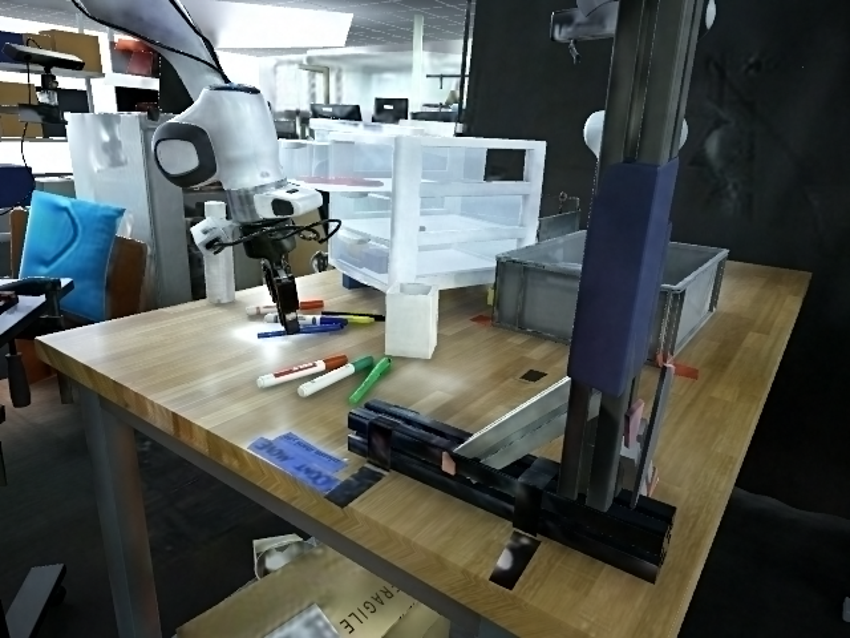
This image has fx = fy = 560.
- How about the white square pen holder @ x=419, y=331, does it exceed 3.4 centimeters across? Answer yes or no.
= yes
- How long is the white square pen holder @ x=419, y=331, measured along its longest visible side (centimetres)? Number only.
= 11.4
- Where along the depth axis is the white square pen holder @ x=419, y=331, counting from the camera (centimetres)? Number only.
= 80.4
